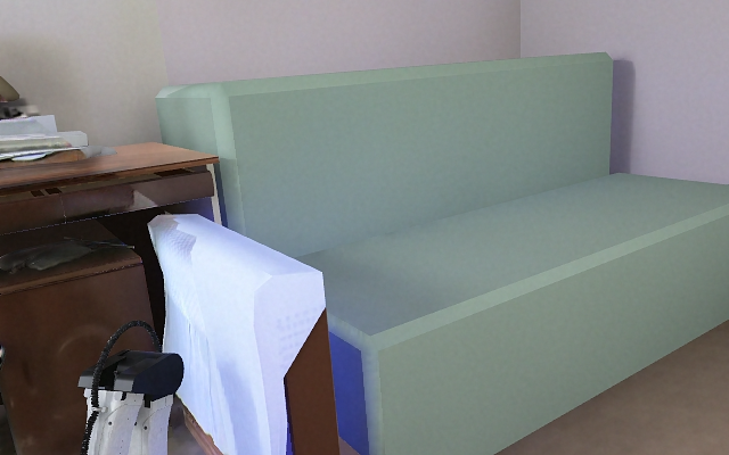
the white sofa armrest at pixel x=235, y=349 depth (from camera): 0.93m.
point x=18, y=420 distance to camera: 1.20m.
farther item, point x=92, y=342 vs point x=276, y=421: Point x=92, y=342.
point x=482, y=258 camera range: 1.32m.
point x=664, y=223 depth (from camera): 1.47m.
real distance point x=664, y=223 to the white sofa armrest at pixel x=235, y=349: 1.11m.
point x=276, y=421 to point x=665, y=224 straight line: 1.09m.
